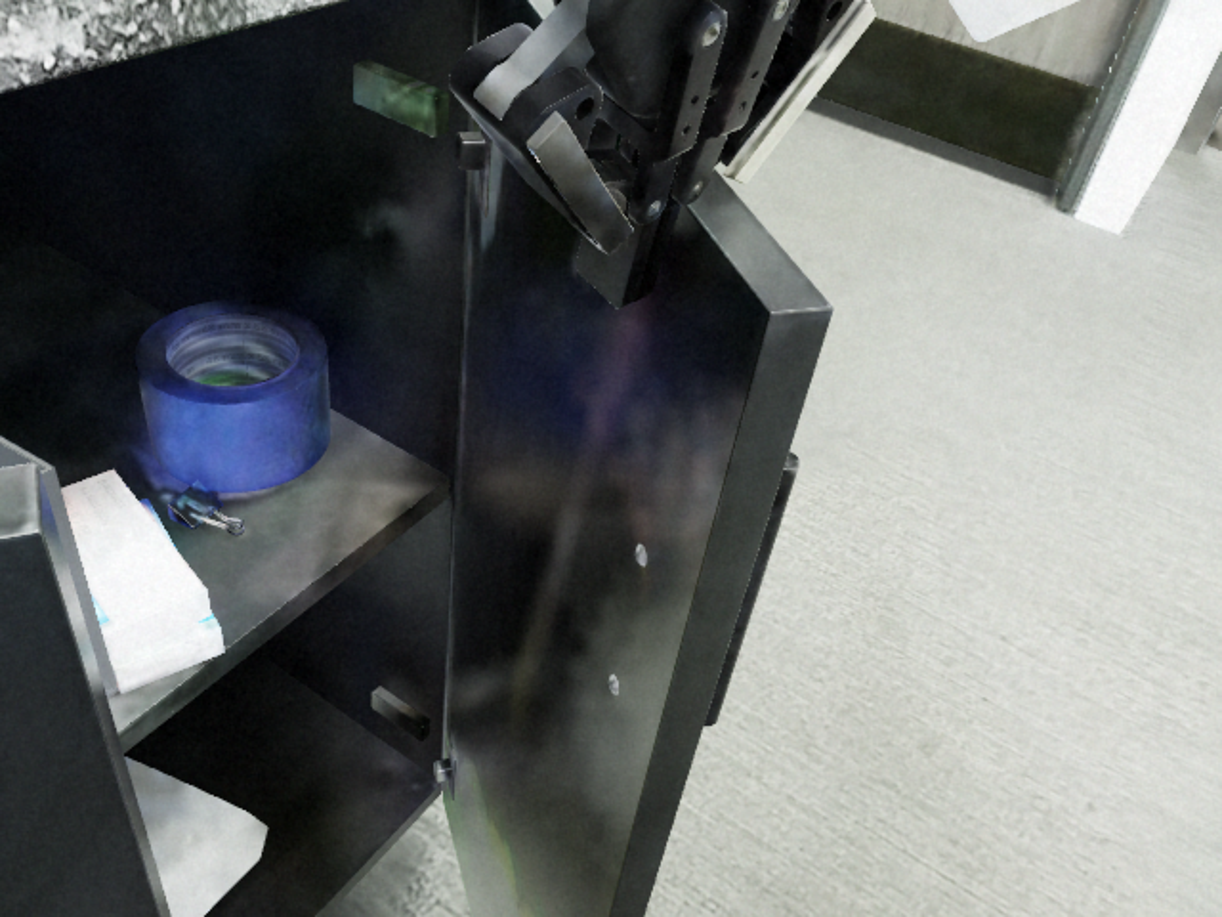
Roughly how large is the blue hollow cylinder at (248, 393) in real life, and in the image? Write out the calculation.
Actual size ≈ 10.9 cm
Edge pixels: (145, 408), (328, 382)
Apparent size = √((328 − 145)² + (408 − 382)²) = 185 px
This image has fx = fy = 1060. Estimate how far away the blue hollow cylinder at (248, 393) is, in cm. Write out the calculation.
Distance = focal length × actual size / apparent size = 1060 × 10.9 / 185 = 62.5 cm
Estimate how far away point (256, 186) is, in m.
0.67
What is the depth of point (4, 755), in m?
0.21
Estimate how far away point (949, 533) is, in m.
1.47
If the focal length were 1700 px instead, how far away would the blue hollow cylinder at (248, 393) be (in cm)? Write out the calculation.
Distance = focal length × actual size / apparent size = 1700 × 10.9 / 185 = 100.2 cm
